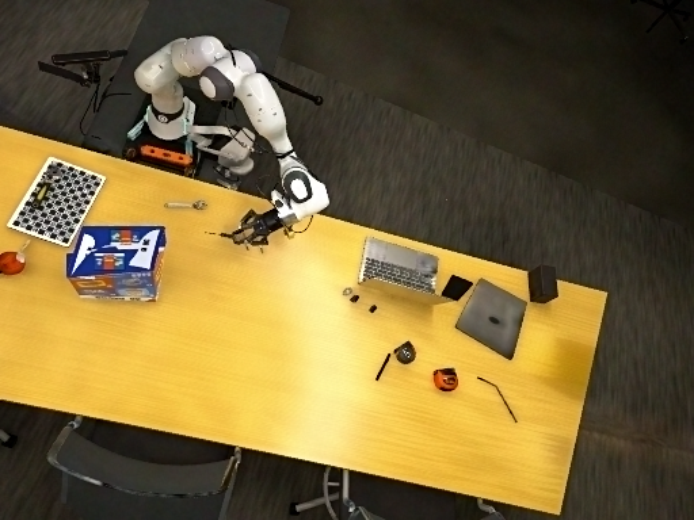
the closed laptop at x=496, y=329 distance from the black box at x=538, y=276 (feet): 1
the black box at x=538, y=276 rearward offset from the snack box at x=125, y=252 (feet): 2
the closed laptop at x=496, y=329 range from camera (feet): 7
